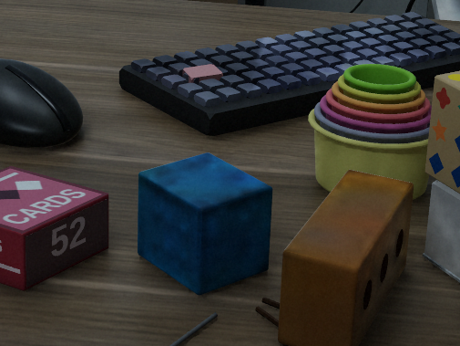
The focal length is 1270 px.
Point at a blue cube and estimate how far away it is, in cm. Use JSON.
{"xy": [211, 208], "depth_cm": 65.4}
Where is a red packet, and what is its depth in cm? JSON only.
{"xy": [21, 229], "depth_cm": 66.0}
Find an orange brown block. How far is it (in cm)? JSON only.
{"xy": [332, 284], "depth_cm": 60.3}
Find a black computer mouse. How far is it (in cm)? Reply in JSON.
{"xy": [18, 97], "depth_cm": 85.2}
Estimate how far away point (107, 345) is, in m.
0.624
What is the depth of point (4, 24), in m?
1.090
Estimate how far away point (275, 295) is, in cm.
67.4
